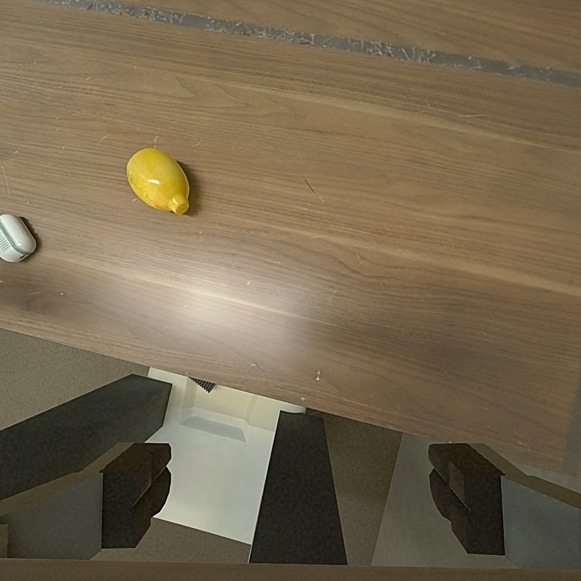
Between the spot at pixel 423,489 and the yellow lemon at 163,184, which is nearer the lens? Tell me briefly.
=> The yellow lemon at 163,184 is nearer the lens.
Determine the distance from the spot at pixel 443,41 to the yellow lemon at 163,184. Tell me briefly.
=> That's roughly 40.3 cm.
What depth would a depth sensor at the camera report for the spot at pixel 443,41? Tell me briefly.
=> Approximately 34.2 cm.
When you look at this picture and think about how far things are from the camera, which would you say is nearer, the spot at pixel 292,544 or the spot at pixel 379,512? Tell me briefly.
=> Pretty sure it's the spot at pixel 292,544.
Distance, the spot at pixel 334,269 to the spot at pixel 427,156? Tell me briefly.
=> Looks like 18.9 cm.
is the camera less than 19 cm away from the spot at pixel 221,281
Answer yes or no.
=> no
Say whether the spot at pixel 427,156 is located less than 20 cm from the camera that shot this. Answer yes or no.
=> no
